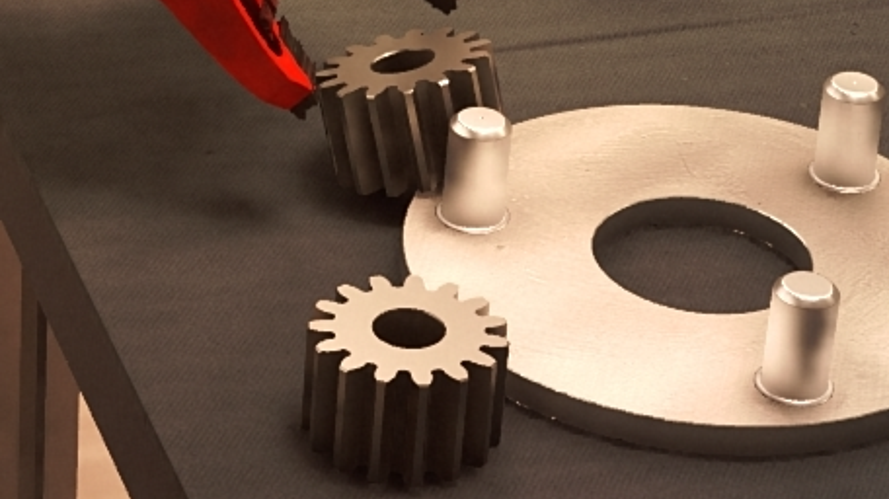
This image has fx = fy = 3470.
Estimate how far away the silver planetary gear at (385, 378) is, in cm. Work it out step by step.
Actual span ≈ 4.2 cm
Edge pixels: (304, 374), (504, 386)
Span in the image = sqrt((504 - 304)^2 + (386 - 374)^2) = 200 px
Depth = focal length * actual span / span in the image = 3470 * 4.2 / 200 = 72.9 cm
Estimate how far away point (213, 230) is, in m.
0.798
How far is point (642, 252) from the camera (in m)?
0.805
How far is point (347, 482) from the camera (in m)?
0.717
